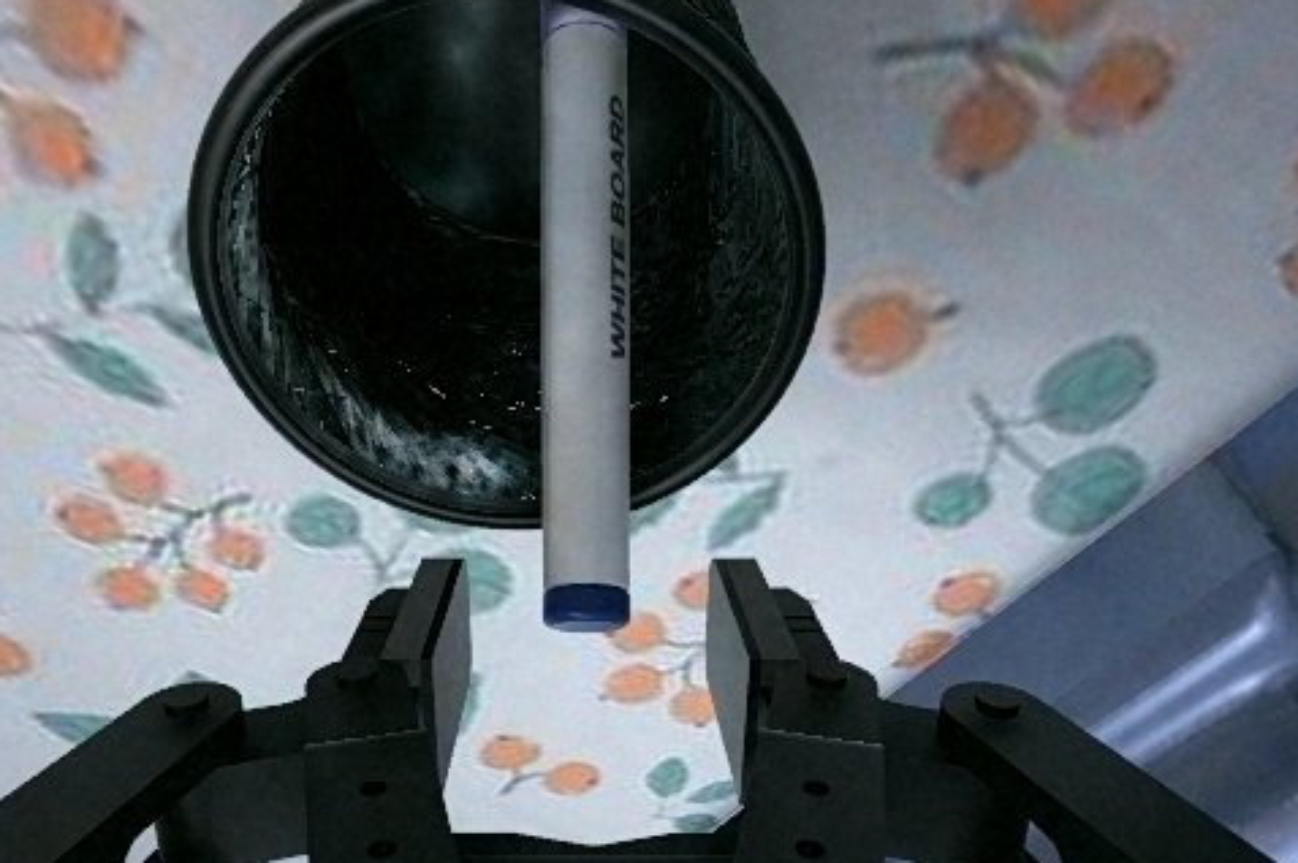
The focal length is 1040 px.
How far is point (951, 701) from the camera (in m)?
0.119
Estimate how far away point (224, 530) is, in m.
0.316
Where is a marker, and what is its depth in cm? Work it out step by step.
Location: (601, 519)
Endpoints: (541, 327), (629, 327)
Span in pixels = 629 - 541 = 88 px
Physical span ≈ 1.5 cm
Depth = focal length * physical span / span in pixels = 1040 * 1.5 / 88 = 17.7 cm
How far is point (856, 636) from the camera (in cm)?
35.1
